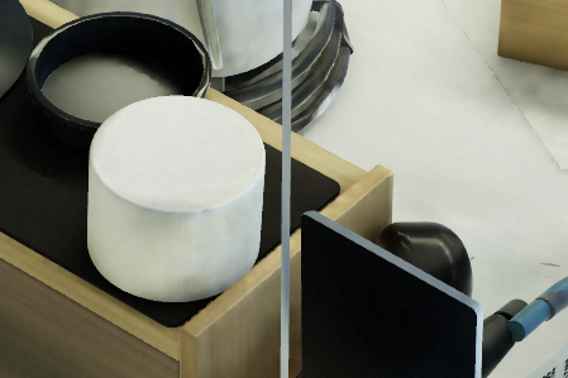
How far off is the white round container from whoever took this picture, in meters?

~1.33m.

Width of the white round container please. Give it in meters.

~0.06m.

